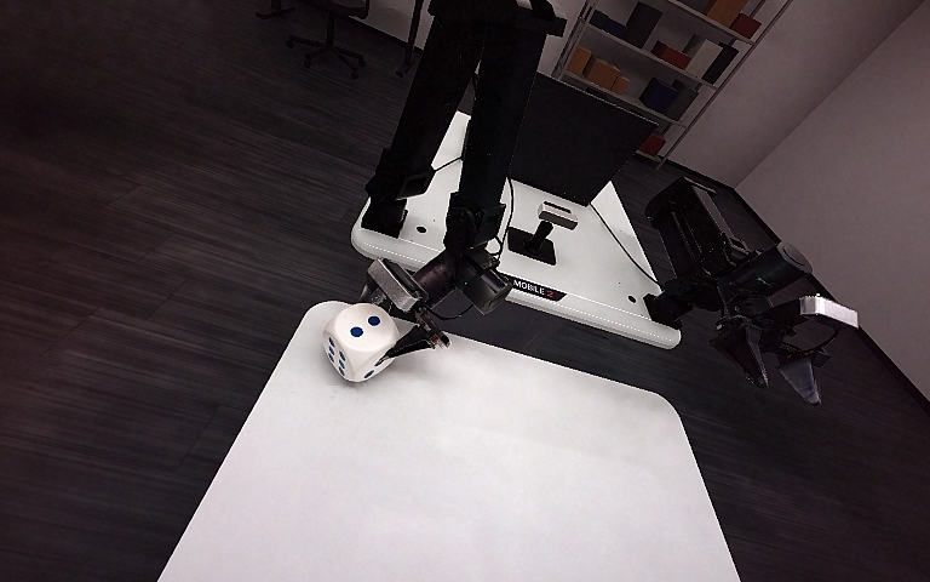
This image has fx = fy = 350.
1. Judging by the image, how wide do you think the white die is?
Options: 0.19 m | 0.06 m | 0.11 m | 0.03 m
0.11 m
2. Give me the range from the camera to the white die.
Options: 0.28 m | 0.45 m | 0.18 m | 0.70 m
0.45 m
